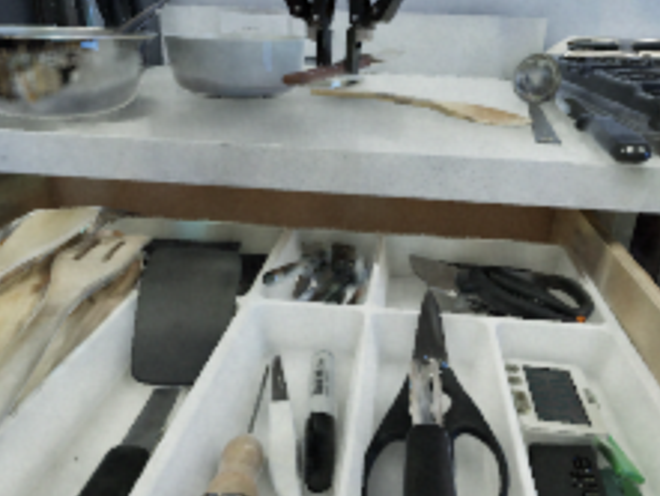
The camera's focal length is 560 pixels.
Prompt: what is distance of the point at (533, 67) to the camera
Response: 71.5 centimetres

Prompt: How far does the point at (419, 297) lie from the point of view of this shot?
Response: 54.7 centimetres

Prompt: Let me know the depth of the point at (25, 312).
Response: 41.1 centimetres

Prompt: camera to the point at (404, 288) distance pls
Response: 56.4 centimetres

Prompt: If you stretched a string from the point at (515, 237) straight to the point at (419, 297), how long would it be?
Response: 16.5 centimetres

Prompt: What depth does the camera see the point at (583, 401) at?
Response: 37.3 centimetres

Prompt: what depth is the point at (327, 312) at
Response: 43.9 centimetres

